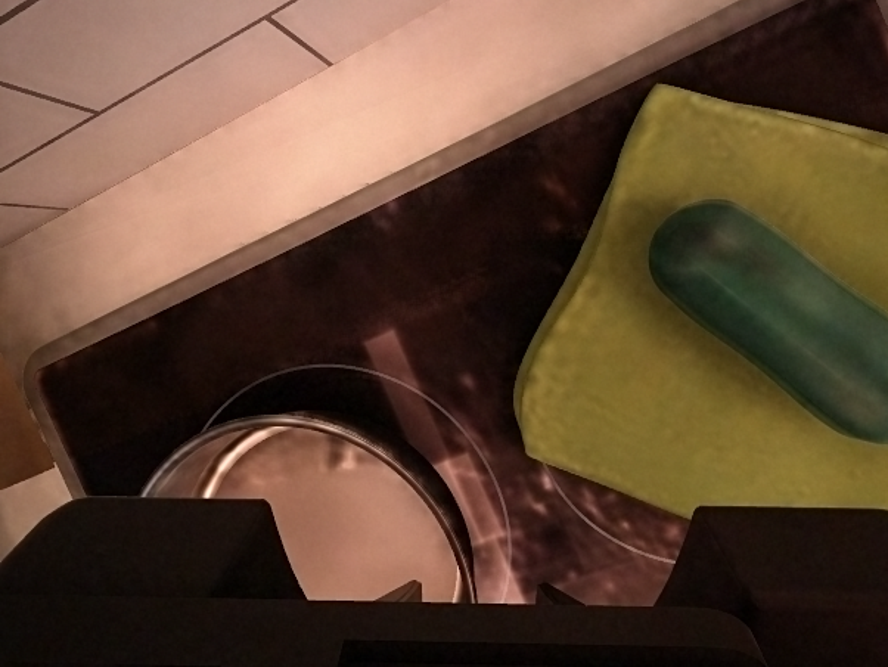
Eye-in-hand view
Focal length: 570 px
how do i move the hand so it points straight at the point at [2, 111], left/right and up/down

Jog 104 mm to the left and 120 mm up.

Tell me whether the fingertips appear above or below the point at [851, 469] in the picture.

The fingertips appear below the point at [851, 469] in the picture.

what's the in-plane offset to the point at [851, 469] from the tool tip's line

Roughly 93 mm to the right and 37 mm up.

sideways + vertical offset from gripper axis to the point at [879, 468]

Go 99 mm to the right and 38 mm up.

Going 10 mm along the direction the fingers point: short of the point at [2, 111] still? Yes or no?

yes

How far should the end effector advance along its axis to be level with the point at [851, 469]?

8 mm more.

